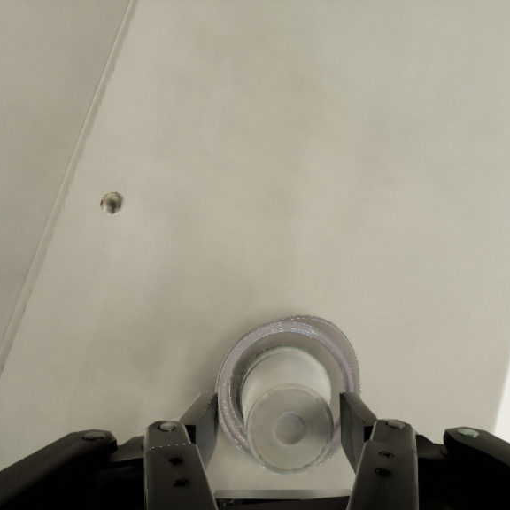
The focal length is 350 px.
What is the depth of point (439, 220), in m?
0.211
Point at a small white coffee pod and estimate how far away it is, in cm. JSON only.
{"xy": [270, 409], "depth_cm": 14.5}
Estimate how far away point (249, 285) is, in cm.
20.9
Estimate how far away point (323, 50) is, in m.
0.223
